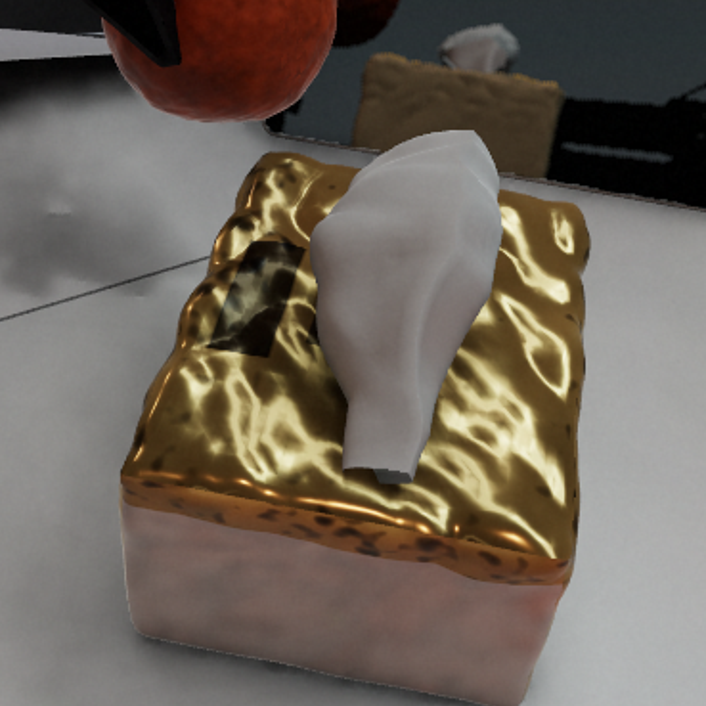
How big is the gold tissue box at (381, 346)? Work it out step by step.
Actual size ≈ 13.7 cm
Edges: (317, 671), (423, 135)
Size in the image = √((423 - 317)² + (671 - 135)²) = 546 px
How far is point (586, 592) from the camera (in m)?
0.286
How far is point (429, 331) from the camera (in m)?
0.229
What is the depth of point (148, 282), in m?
0.366
